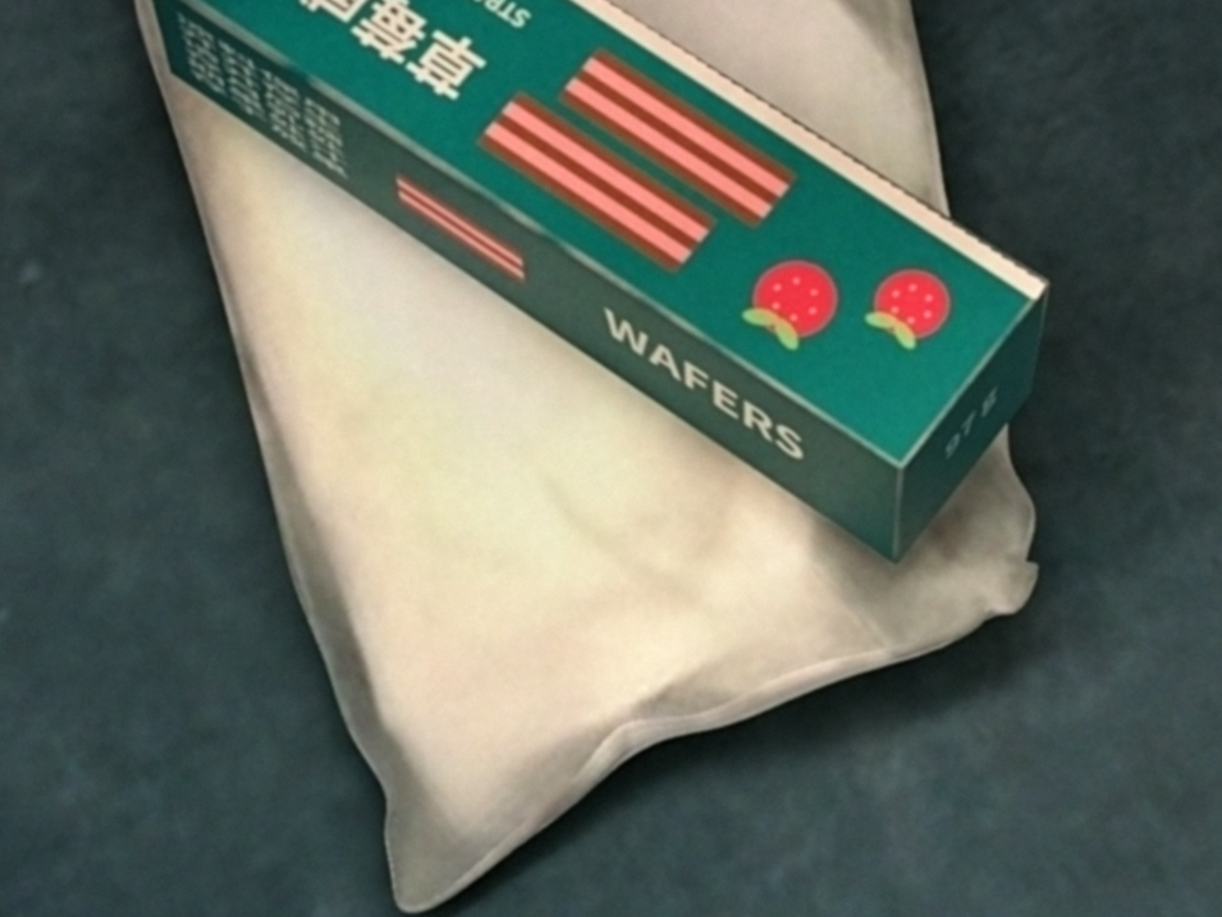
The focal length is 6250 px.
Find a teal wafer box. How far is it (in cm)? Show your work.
Position in the image: (842, 355)
Endpoints: (508, 302), (680, 47)
Apparent size = sqrt((680 - 508)**2 + (302 - 47)**2) = 308 px
Real size ~ 7.3 cm
Depth = focal length * real size / apparent size = 6250 * 7.3 / 308 = 148.1 cm
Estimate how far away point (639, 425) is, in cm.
144.0
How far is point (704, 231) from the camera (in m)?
1.408
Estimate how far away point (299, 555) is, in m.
1.456
